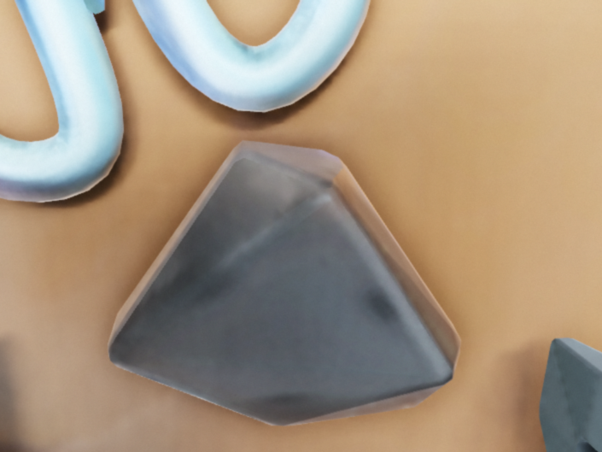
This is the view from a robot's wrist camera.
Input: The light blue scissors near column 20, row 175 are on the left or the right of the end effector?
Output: Left.
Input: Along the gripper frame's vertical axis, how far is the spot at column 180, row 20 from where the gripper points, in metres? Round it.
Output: Up 0.05 meters.
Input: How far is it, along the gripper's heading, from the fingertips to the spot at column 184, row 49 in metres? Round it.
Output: 0.01 meters.
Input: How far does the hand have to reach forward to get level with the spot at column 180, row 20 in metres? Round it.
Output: 0.01 meters.
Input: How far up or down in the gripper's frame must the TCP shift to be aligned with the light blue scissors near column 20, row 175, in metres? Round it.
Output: Up 0.03 meters.
